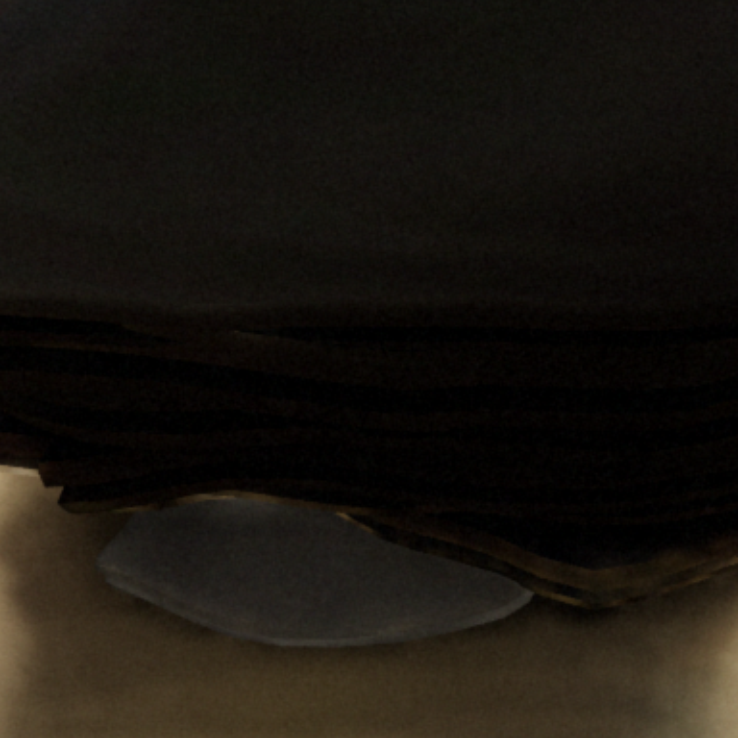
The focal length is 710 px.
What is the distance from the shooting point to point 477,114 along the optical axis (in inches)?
4.02

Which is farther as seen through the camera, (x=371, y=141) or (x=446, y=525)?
(x=446, y=525)

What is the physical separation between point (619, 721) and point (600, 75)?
0.116 m

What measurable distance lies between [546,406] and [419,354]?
0.019 meters

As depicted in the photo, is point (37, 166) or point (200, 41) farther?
point (200, 41)

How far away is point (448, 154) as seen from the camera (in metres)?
0.097

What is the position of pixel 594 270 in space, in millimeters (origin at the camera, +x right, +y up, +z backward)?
(27, 12, -81)

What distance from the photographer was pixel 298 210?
0.095m

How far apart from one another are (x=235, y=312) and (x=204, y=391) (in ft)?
0.045

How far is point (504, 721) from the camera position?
0.455 feet

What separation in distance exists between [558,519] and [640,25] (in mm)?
92

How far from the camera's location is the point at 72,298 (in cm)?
8.7

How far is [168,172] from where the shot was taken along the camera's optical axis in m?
0.102

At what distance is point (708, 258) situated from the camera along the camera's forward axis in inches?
3.14

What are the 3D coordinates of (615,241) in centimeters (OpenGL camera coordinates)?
(3.1, 1.6, -8.3)

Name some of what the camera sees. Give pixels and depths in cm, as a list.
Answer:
- folded black towel (496,483): 11.7 cm

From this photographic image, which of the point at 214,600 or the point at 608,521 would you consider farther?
the point at 214,600

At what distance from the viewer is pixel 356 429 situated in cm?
11.5
